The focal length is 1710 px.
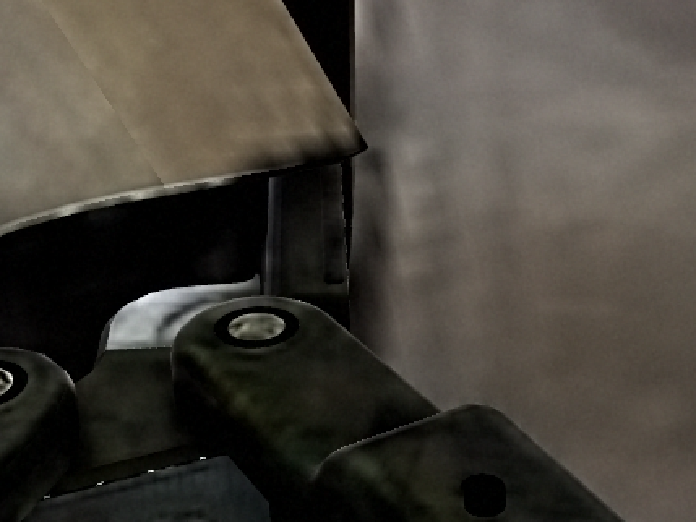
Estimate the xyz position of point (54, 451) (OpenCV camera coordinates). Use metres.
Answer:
(-0.019, 0.012, 0.112)

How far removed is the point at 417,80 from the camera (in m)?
0.15

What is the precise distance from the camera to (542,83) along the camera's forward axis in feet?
0.48

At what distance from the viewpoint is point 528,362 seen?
0.15 metres

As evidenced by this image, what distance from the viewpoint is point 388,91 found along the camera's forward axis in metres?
0.15

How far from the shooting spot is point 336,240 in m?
0.14

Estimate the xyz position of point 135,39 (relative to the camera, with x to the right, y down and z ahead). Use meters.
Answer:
(-0.016, -0.016, 0.127)

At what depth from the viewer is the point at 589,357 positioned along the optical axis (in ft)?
0.48

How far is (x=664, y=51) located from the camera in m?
0.15

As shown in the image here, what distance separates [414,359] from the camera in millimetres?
146

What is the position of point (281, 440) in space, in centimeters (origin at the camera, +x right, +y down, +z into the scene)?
(-0.4, 1.1, 10.8)

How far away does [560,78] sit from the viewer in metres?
0.15
